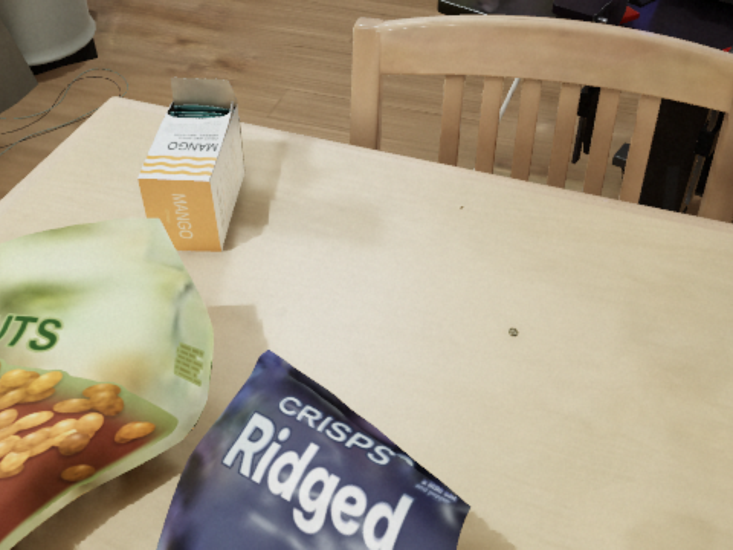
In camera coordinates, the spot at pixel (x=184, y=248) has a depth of 87.5cm.
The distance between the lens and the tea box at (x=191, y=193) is 82.7cm.
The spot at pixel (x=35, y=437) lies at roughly 61.3cm from the camera.
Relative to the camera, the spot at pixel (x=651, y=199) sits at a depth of 122.0cm.
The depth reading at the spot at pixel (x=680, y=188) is 118.3cm.
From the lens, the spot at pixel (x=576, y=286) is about 83.5cm away.
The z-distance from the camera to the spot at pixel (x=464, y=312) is 81.2cm.
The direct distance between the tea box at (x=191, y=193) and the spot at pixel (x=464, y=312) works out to 27.6cm.
